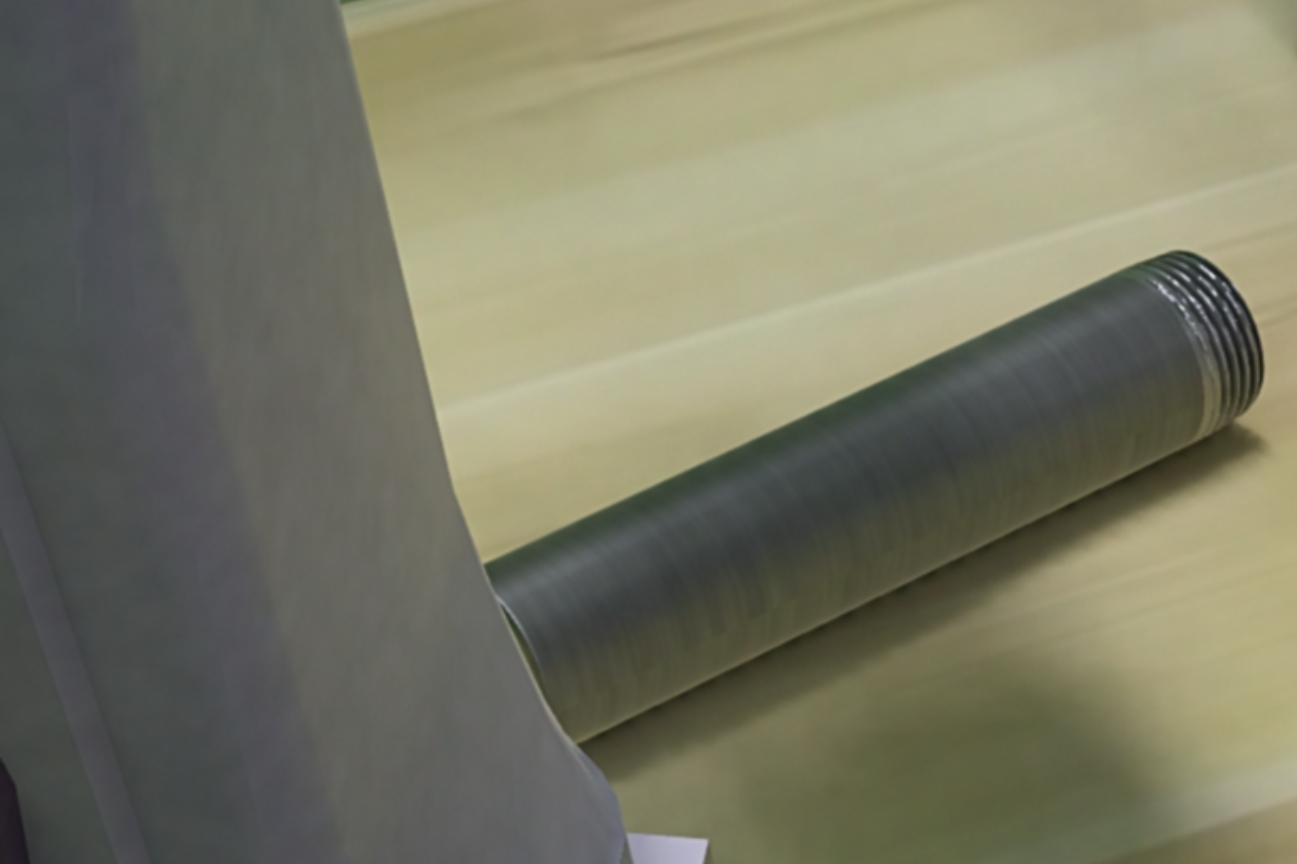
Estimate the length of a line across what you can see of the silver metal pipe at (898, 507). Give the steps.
True span ≈ 3.2 cm
Opposite edges: (846, 395), (928, 572)
Apparent span = sqrt((928 - 846)^2 + (572 - 395)^2) = 195 px
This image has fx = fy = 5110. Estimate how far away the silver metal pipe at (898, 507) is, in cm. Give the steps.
Depth = focal length * true span / apparent span = 5110 * 3.2 / 195 = 83.9 cm
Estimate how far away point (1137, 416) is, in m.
0.850
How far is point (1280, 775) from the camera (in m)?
0.794
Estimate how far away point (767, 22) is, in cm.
101.8
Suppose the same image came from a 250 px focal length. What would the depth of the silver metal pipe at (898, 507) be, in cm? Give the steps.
Depth = focal length * true span / apparent span = 250 * 3.2 / 195 = 4.1 cm
